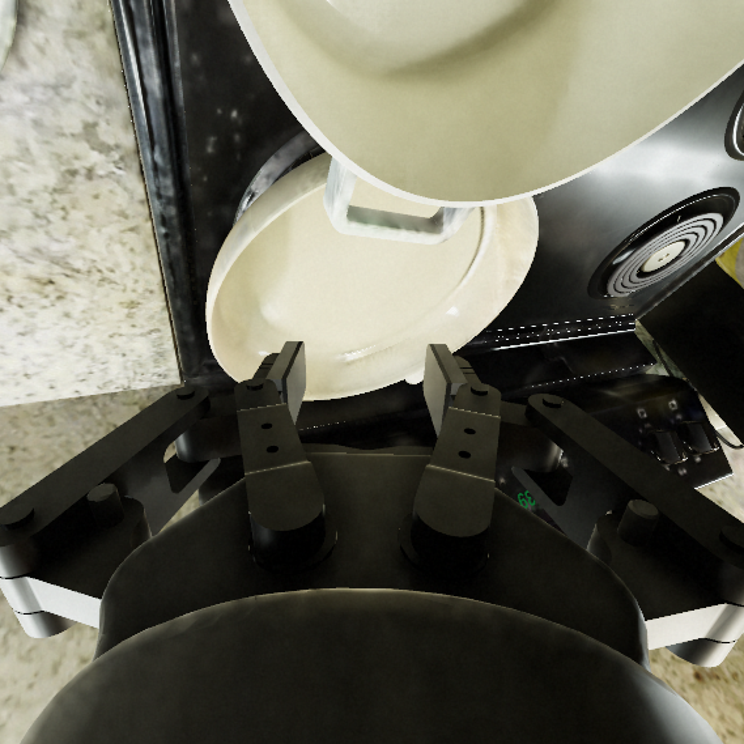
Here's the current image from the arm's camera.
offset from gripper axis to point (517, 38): Right 3.3 inches, up 5.6 inches
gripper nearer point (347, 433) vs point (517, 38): Point (517, 38)
